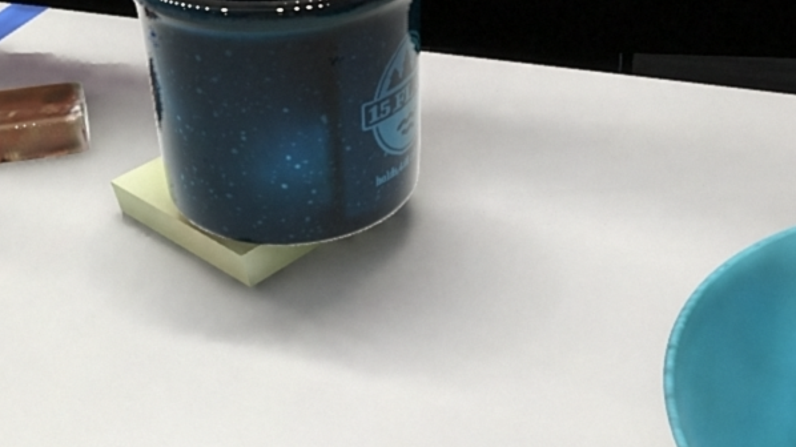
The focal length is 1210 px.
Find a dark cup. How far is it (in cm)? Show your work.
Position in the image: (301, 84)
Edge pixels: (149, 75), (420, 75)
Span in pixels = 420 - 149 = 271 px
Real span: about 9.3 cm
Distance from the camera = focal length * real span / span in pixels = 1210 * 9.3 / 271 = 41.5 cm
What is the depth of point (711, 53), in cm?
64.8
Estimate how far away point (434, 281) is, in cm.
43.0
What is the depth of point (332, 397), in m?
0.380
